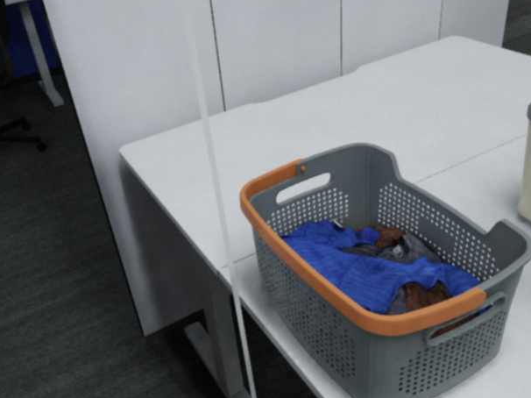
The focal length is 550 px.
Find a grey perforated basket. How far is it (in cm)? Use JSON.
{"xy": [374, 354], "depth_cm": 65.2}
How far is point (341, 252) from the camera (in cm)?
88.2
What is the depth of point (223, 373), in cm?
158.9
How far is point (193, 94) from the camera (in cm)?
153.9
